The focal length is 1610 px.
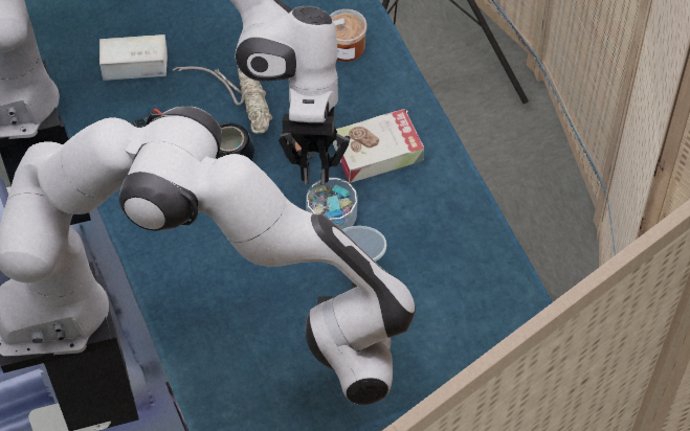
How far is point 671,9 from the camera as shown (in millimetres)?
2886

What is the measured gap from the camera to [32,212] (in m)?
2.61

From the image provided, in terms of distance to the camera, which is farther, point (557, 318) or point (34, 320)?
point (34, 320)

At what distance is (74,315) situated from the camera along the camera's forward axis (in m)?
2.85

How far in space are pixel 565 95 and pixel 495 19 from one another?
36.8 cm

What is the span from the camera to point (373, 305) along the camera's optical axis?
2.55 metres

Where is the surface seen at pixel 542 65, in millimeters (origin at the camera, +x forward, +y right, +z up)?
(4116, 506, 384)

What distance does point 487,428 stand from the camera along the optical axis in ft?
6.57

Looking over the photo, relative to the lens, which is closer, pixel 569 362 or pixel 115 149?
pixel 569 362

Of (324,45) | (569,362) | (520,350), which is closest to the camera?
(520,350)

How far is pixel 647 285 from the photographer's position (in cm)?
203.9

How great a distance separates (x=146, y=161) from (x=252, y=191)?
0.547ft

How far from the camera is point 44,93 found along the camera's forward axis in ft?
10.37

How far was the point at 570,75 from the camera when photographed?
3896 mm

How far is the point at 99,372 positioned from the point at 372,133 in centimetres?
69.8

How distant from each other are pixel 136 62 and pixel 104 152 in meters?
0.81

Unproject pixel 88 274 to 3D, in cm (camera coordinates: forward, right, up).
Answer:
(284.1, -45.4, -10.5)
